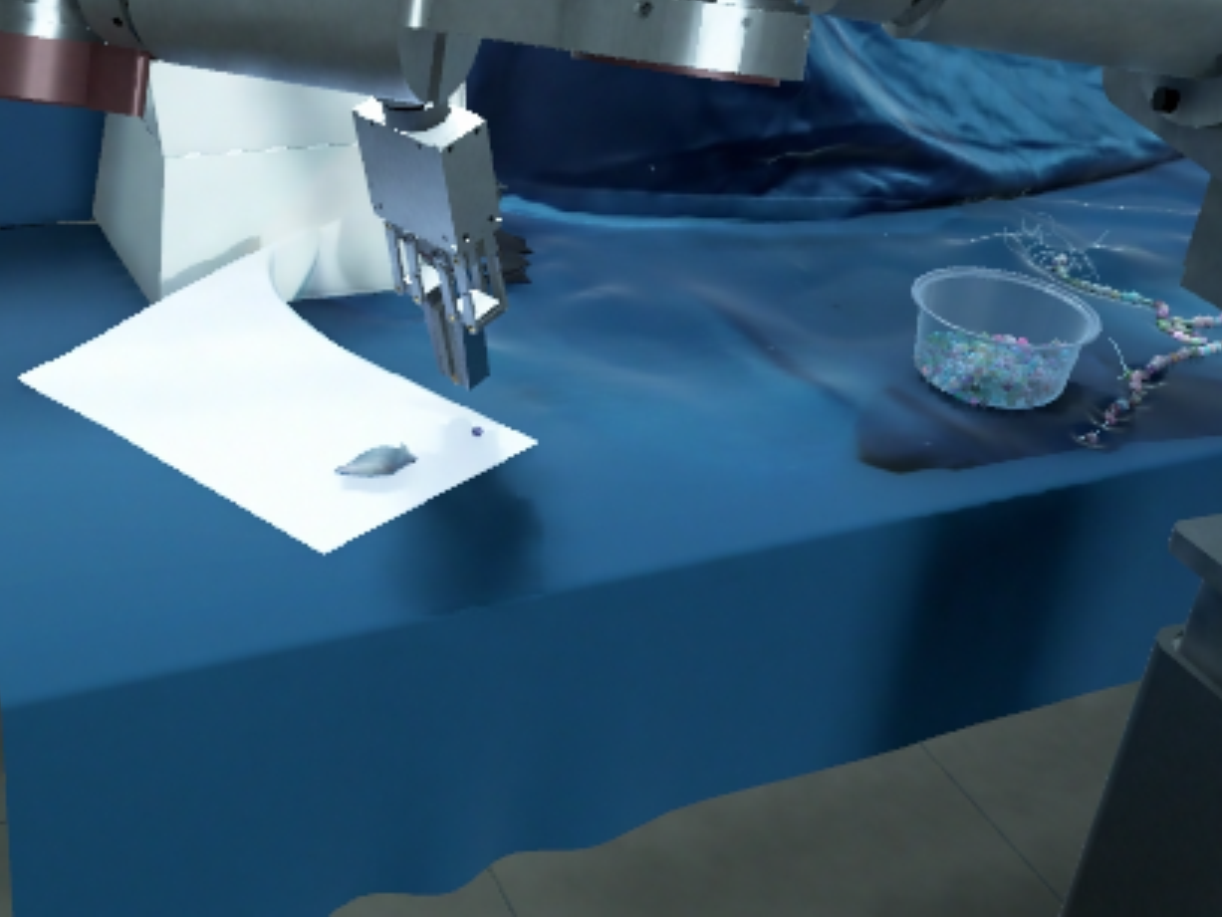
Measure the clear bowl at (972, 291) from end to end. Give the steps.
True size ≈ 11.8 cm
Endpoints: (920, 313), (1075, 361)
Size in the image = √((1075 - 920)² + (361 - 313)²) = 162 px
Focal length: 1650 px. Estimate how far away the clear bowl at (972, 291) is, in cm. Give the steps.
Distance = focal length · true size / size in the image = 1650 · 11.8 / 162 = 120.2 cm
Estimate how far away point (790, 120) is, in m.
1.51
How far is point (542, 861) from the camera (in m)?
1.82
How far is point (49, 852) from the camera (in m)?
0.92
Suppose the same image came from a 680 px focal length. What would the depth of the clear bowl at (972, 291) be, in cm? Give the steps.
Distance = focal length · true size / size in the image = 680 · 11.8 / 162 = 49.5 cm
